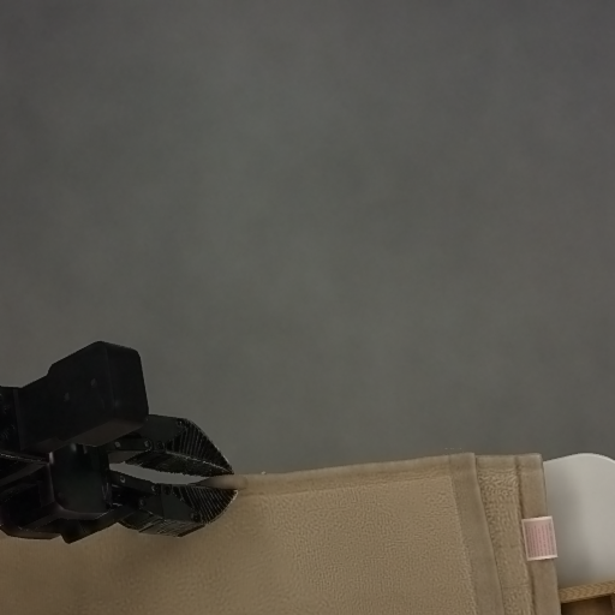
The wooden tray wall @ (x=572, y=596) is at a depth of 1.54m.
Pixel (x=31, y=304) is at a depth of 2.41m.
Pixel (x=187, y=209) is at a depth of 2.44m.
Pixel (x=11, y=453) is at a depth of 1.30m.
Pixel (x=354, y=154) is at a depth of 2.47m.
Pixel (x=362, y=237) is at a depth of 2.44m.
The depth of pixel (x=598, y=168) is 2.47m.
